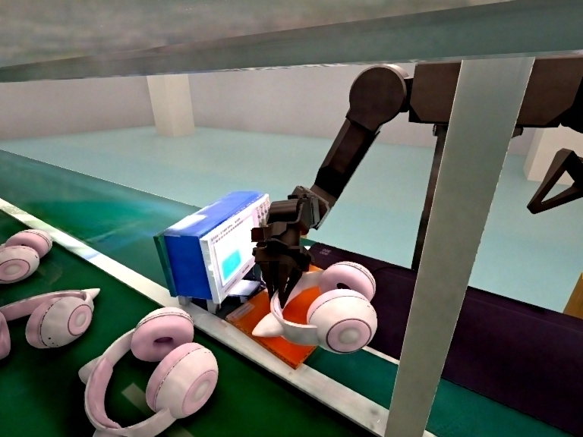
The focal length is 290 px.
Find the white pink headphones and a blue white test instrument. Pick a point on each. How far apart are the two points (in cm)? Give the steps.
White pink headphones: pixel (66, 322), depth ≈ 50.1 cm
Blue white test instrument: pixel (213, 271), depth ≈ 54.6 cm
Offset across the image ≈ 25.8 cm
Depth offset = 54.6 − 50.1 = 4.5 cm
Total distance = √(offset across the image² + depth offset²) = √(25.8² + 4.5²) = 26.2 cm
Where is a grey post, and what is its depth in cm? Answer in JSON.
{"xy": [460, 221], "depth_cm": 24.4}
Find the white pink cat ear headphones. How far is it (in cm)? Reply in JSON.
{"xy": [349, 328], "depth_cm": 38.5}
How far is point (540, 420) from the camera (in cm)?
40.8
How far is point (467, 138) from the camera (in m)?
0.22
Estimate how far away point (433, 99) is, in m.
0.57
